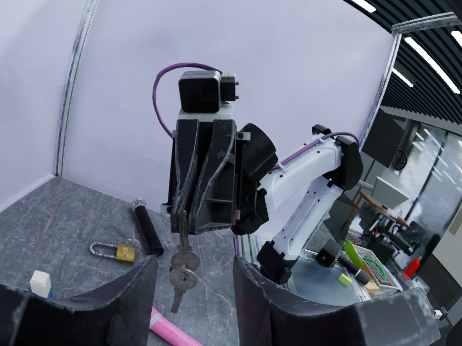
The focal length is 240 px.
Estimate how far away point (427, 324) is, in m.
0.024
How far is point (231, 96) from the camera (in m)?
0.234
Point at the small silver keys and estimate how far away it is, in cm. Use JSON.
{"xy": [180, 287], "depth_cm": 15.7}
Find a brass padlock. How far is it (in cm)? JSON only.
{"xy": [123, 251], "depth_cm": 56.3}
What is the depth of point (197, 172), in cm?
22.6
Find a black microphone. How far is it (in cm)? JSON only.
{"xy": [151, 237], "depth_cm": 61.2}
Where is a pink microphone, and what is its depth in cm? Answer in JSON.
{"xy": [183, 340], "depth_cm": 38.4}
